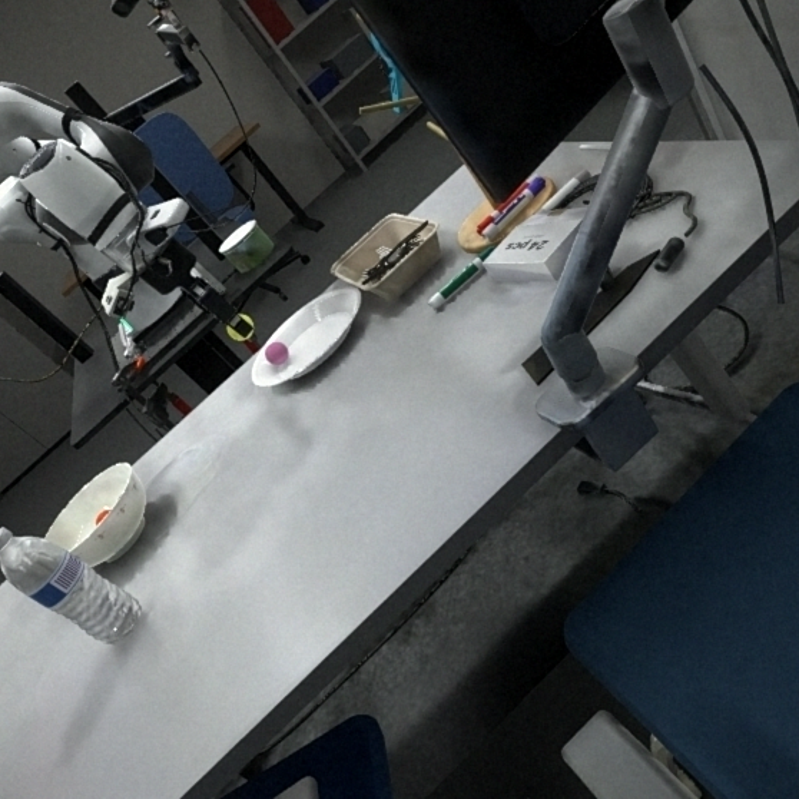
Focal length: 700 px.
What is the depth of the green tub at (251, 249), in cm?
154.0
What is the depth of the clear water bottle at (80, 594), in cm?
81.8
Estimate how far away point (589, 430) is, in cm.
65.9
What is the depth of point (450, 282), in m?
0.978
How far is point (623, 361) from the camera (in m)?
0.654
